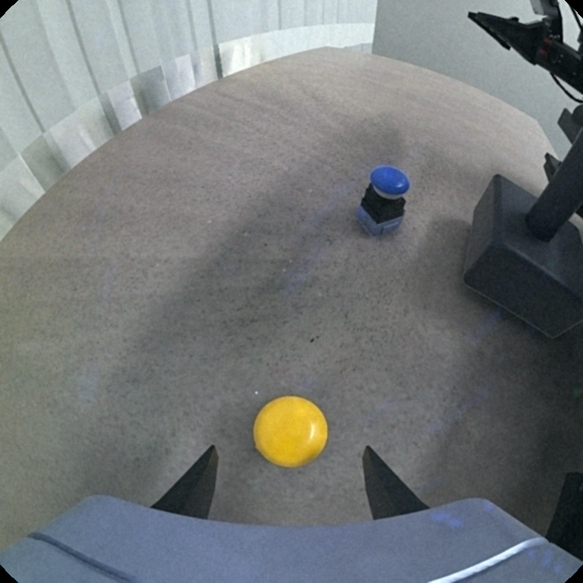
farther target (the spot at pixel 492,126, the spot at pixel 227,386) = the spot at pixel 492,126
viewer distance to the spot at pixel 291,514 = 6 in
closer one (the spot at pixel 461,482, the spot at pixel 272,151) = the spot at pixel 461,482
